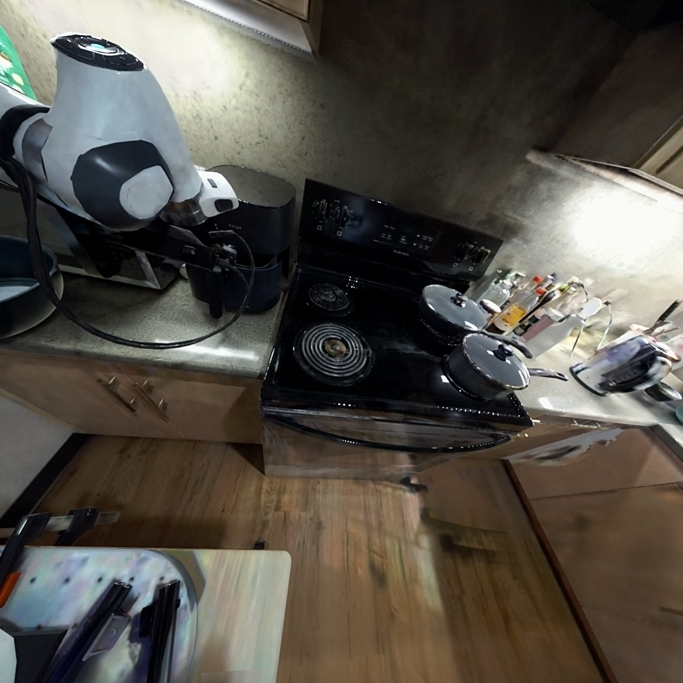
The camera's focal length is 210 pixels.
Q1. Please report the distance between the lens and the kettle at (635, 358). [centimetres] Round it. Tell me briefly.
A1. 76 centimeters or so.

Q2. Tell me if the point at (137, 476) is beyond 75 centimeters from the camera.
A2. Yes.

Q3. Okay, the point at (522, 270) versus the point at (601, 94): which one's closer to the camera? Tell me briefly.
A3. The point at (601, 94) is nearer.

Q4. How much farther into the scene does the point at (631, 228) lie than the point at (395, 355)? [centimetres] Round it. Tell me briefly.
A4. By about 22 centimeters.

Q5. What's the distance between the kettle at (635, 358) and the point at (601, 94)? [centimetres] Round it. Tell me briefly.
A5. roughly 85 centimeters

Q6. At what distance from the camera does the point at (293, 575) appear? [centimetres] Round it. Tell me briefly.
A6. About 90 centimeters from the camera.

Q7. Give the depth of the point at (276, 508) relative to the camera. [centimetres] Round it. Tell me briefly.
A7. About 103 centimeters.

